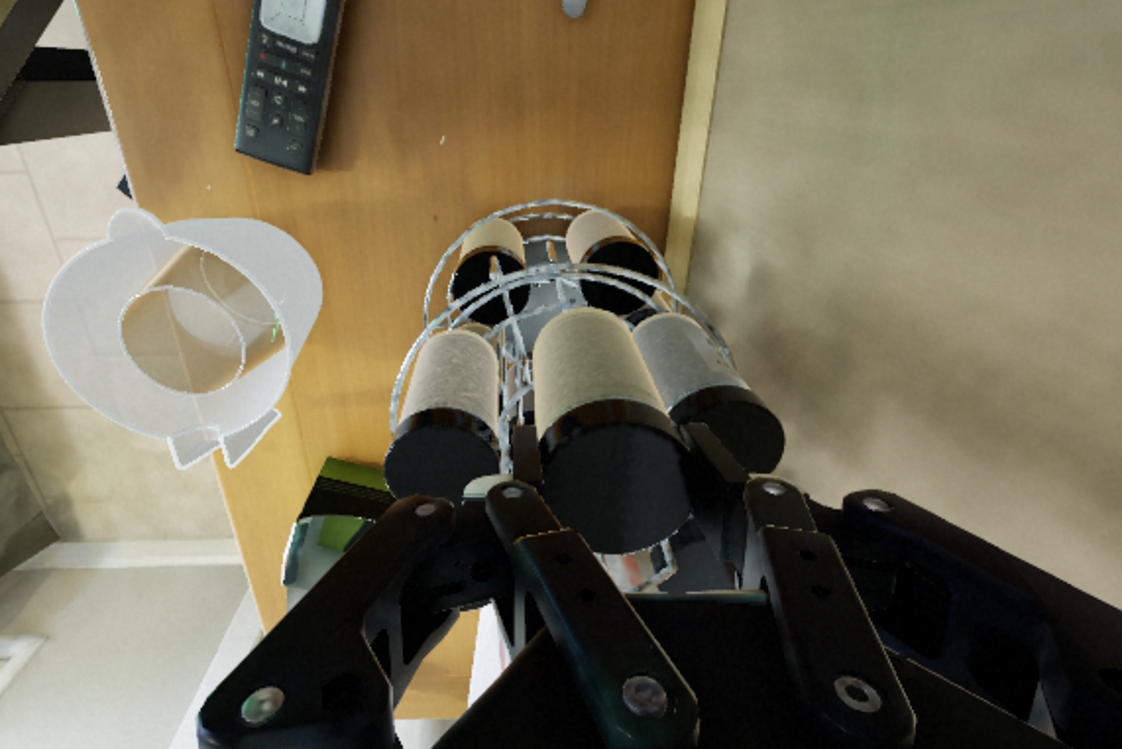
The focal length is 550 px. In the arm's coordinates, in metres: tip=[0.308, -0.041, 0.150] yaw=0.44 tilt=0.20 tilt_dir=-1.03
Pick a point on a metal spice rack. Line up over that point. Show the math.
Metal spice rack: at (543, 260)
Spot straight below the gripper: (577, 352)
Gap right in the picture ≈ 0.000 m
Gap up in the picture ≈ -0.021 m (measured in the arm's xy plane; from this camera angle, the point appears above the landing spot)
Picture right, in the arm's axes = (cos(yaw), sin(yaw)) = (cos(0.44), sin(0.44)) = (0.905, 0.426)
Picture up, in the arm's axes = (-sin(yaw), cos(yaw)) = (-0.426, 0.905)
Move = gap right * picture right + gap up * picture up = 0.000 * (0.905, 0.426) + (-0.021) * (-0.426, 0.905) = (0.009, -0.019) m
New position = tip + move = (0.308, -0.041) + (0.009, -0.019) = (0.317, -0.060) m
Length of the move = sqrt(0.009^2 + (-0.019)^2) = 0.021 m
Lined up before moving (within 0.02 m)? 0.021 >= 0.02, so no
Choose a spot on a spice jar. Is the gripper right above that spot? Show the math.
Spice jar: at (450, 356)
Spot straight below the gripper: (577, 352)
Gap right in the picture ≈ -0.055 m
Gap up in the picture ≈ -0.013 m
Picture right, in the arm's axes = (cos(yaw), sin(yaw)) = (cos(0.44), sin(0.44)) = (0.905, 0.426)
Picture up, in the arm's axes = (-sin(yaw), cos(yaw)) = (-0.426, 0.905)
Move = gap right * picture right + gap up * picture up = -0.055 * (0.905, 0.426) + (-0.013) * (-0.426, 0.905) = (-0.044, -0.035) m
New position = tip + move = (0.308, -0.041) + (-0.044, -0.035) = (0.264, -0.076) m
Length of the move = sqrt((-0.044)^2 + (-0.035)^2) = 0.056 m
Lined up (within 0.02 m)? 0.056 >= 0.02, so no
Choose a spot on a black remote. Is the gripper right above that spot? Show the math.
Black remote: at (295, 109)
Spot straight below the gripper: (577, 352)
Gap right in the picture ≈ -0.158 m
Gap up in the picture ≈ 0.084 m
Picture right, in the arm's axes = (cos(yaw), sin(yaw)) = (cos(0.44), sin(0.44)) = (0.905, 0.426)
Picture up, in the arm's axes = (-sin(yaw), cos(yaw)) = (-0.426, 0.905)
Move = gap right * picture right + gap up * picture up = -0.158 * (0.905, 0.426) + 0.084 * (-0.426, 0.905) = (-0.179, 0.009) m
New position = tip + move = (0.308, -0.041) + (-0.179, 0.009) = (0.129, -0.032) m
Length of the move = sqrt((-0.179)^2 + 0.009^2) = 0.179 m
Lined up (within 0.02 m)? 0.179 >= 0.02, so no
